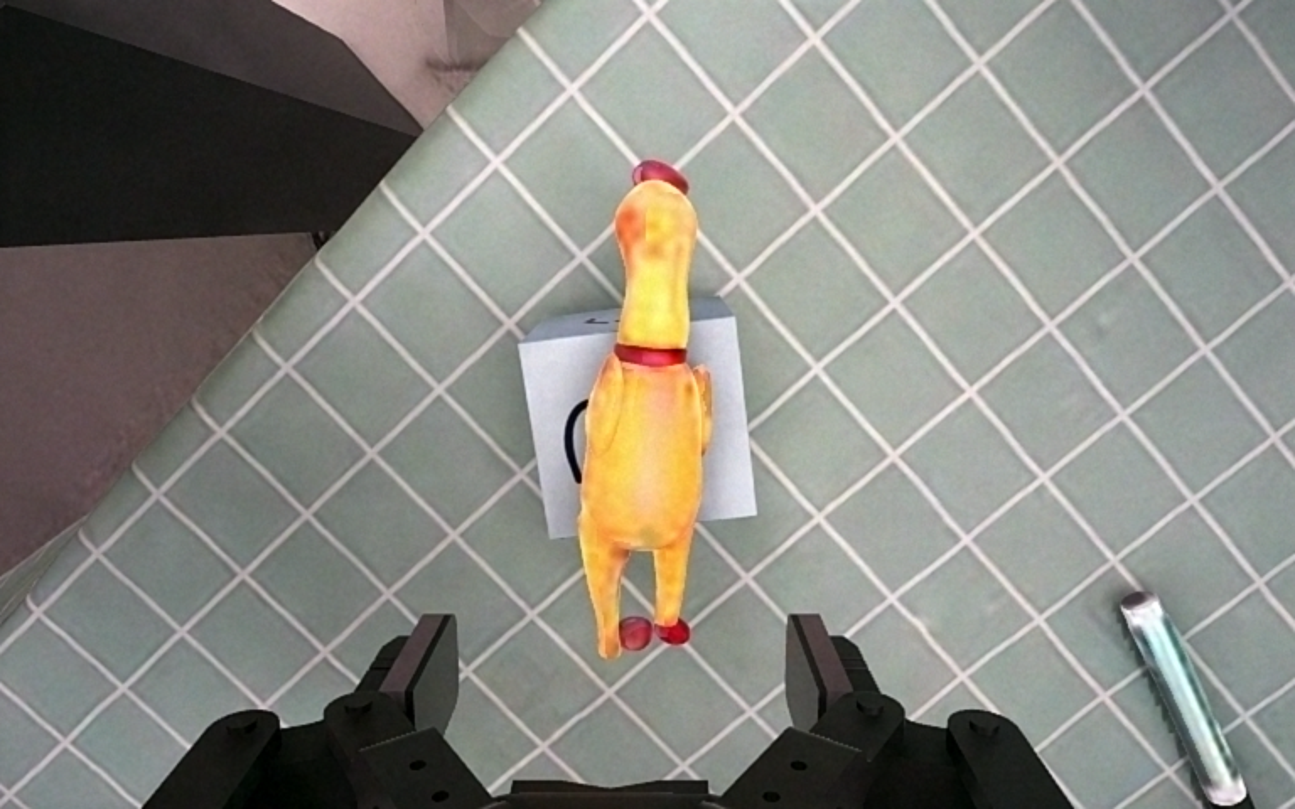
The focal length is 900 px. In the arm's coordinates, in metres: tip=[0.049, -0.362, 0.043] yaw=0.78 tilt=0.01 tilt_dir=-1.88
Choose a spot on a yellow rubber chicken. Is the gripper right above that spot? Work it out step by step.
Yellow rubber chicken: pixel (648, 433)
Where the gripper would land: (630, 548)
Error right in the image: about 0.005 m
Error up in the image: about 0.038 m
Image right, in the arm's axes = (cos(yaw), sin(yaw)) = (cos(0.78), sin(0.78)) = (0.711, 0.703)
Image up, in the arm's axes = (-sin(yaw), cos(yaw)) = (-0.703, 0.711)
Move = error right * image right + error up * image up = 0.005 * (0.711, 0.703) + 0.038 * (-0.703, 0.711) = (-0.023, 0.031) m
Target = tip + move = (0.049, -0.362) + (-0.023, 0.031) = (0.026, -0.331) m
Distance to move = sqrt((-0.023)^2 + 0.031^2) = 0.039 m
Lined up (within 0.02 m)? 0.039 >= 0.02, so no
